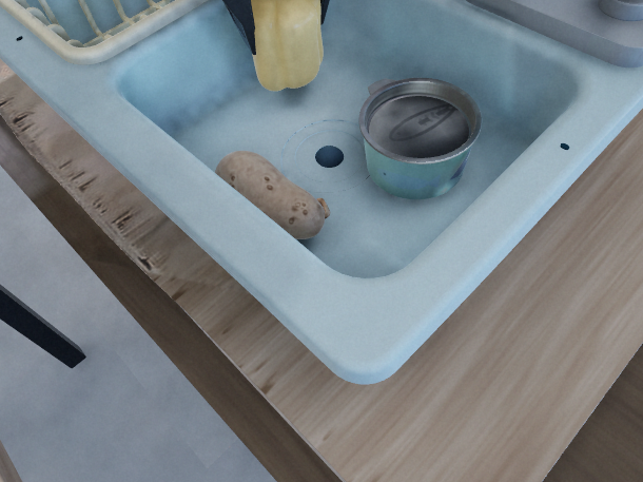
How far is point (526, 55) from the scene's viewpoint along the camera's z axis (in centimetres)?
27.4

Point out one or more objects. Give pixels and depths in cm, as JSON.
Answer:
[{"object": "yellow dish rack", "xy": [119, 39], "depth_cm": 29.1}]

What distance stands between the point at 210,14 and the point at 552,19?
0.198m

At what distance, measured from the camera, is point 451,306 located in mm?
194

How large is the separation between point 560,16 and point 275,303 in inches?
8.15

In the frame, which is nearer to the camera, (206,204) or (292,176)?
(206,204)

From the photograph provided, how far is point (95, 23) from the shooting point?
1.275 feet

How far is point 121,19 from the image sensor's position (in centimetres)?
40.7

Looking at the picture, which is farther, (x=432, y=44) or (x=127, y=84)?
(x=432, y=44)

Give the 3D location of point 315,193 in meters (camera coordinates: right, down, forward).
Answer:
(-0.003, -0.028, 0.295)

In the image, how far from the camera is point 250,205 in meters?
0.225

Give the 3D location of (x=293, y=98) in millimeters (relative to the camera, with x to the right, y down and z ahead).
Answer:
(-19, -96, 342)

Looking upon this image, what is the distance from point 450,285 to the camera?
19.3 centimetres

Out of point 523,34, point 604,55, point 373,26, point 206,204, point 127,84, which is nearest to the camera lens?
point 206,204

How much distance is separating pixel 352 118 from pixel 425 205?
83 millimetres

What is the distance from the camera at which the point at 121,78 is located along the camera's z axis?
0.290 m

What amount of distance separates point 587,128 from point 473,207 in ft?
0.231

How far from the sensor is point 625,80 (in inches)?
9.67
